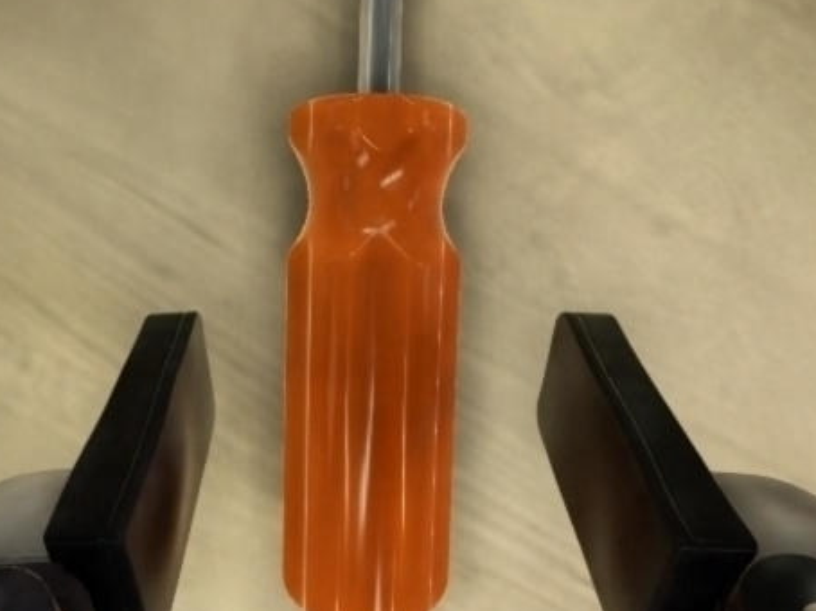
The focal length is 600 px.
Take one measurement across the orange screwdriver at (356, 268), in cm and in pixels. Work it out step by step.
Real size ≈ 2.9 cm
Opposite edges: (287, 267), (459, 271)
Size in the image = √((459 - 287)² + (271 - 267)²) = 172 px
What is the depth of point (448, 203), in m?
0.12
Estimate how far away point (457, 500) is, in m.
0.13
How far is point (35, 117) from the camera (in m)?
0.11
